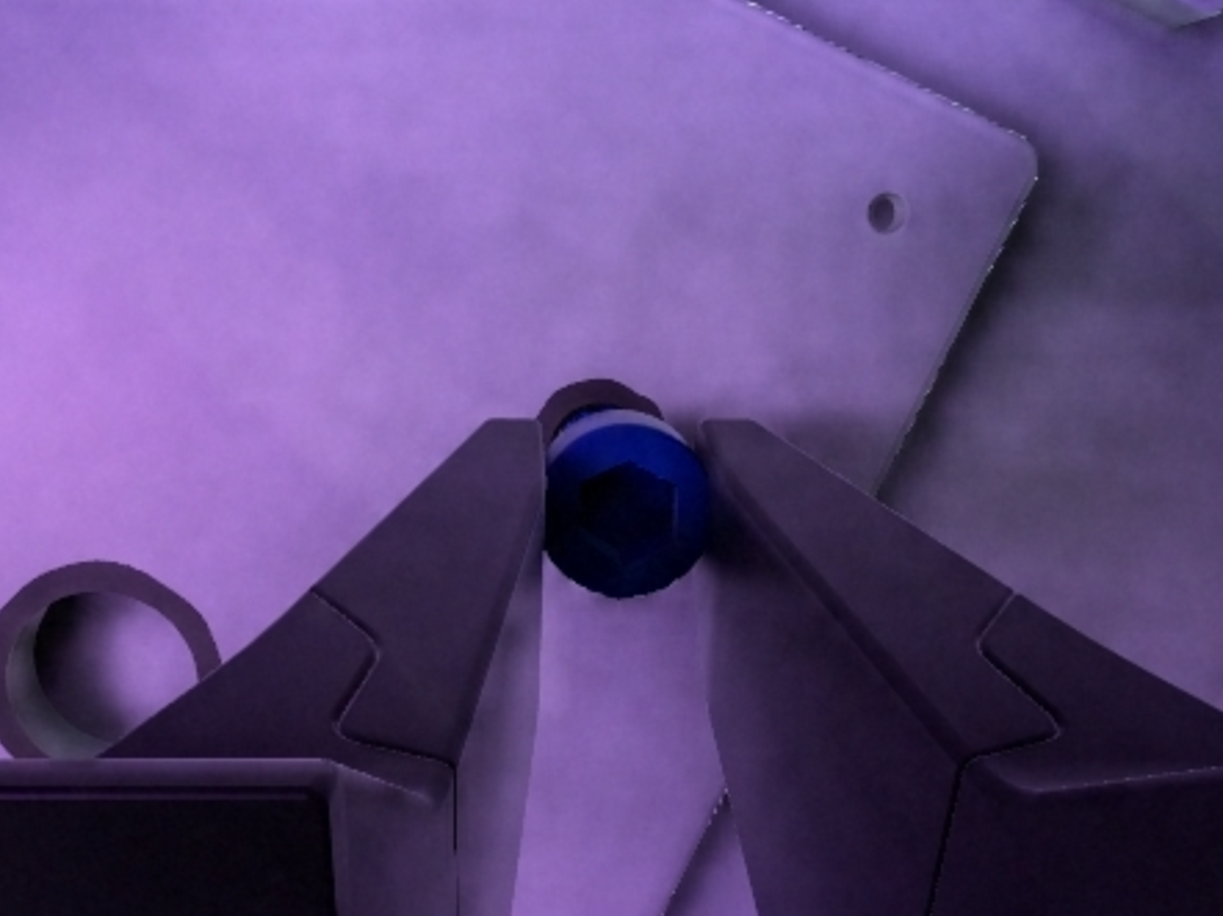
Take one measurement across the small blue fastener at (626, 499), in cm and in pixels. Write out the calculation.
Actual size ≈ 1.4 cm
Opposite edges: (626, 409), (626, 597)
Apparent size = 597 - 409 = 188 px
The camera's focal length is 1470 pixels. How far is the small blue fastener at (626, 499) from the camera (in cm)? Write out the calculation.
Distance = focal length * actual size / apparent size = 1470 * 1.4 / 188 = 10.9 cm
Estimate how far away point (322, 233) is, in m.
0.125
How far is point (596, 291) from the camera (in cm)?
12.6
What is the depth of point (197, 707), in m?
0.065
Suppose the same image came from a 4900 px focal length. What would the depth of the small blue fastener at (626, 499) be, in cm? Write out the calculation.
Distance = focal length * actual size / apparent size = 4900 * 1.4 / 188 = 36.5 cm
